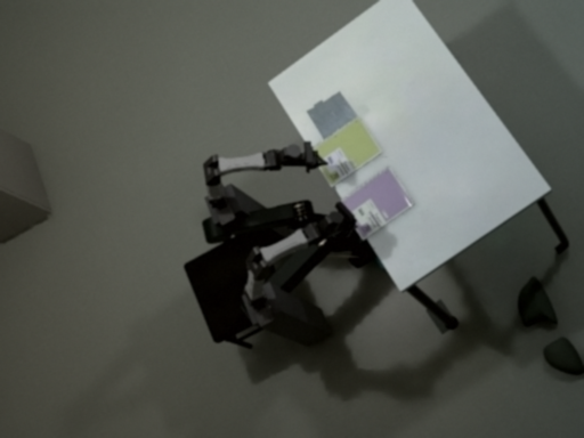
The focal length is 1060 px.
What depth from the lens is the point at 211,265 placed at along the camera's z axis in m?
4.945

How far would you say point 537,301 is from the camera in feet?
15.604

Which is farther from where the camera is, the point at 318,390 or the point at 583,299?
the point at 318,390

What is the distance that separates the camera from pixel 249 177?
18.055 ft

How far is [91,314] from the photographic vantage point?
563.5 cm

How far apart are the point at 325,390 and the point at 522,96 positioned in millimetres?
1694

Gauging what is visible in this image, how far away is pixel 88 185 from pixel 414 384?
2141 mm

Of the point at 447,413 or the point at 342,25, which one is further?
the point at 342,25

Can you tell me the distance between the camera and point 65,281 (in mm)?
5743

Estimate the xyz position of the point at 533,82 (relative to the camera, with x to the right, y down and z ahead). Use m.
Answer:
(1.154, -0.652, 5.088)

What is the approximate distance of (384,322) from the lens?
5057 mm

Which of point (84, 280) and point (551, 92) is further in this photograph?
point (84, 280)

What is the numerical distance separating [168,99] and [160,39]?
372mm

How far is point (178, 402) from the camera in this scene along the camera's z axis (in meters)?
5.334

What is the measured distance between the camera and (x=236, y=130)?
5597mm

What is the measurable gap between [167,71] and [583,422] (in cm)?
285.9

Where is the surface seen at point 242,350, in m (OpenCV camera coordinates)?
(-0.246, 0.654, 5.279)
